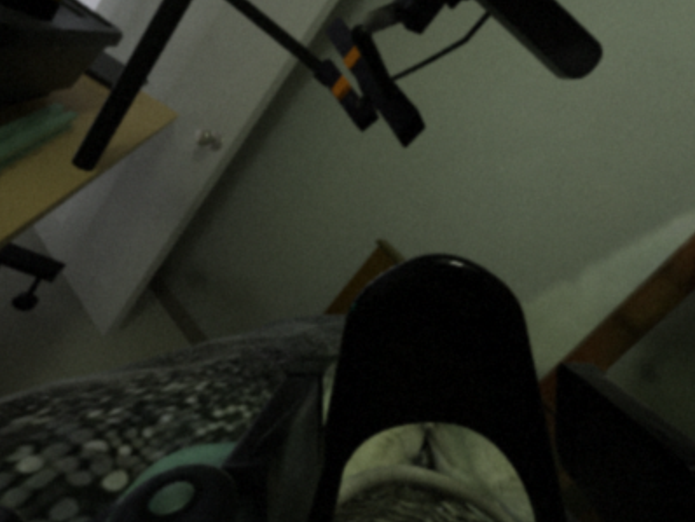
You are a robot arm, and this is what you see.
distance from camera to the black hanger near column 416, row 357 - 9 cm
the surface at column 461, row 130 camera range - 113 cm
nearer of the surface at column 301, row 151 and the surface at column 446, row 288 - the surface at column 446, row 288
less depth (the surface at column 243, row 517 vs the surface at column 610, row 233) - the surface at column 243, row 517
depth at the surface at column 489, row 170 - 109 cm
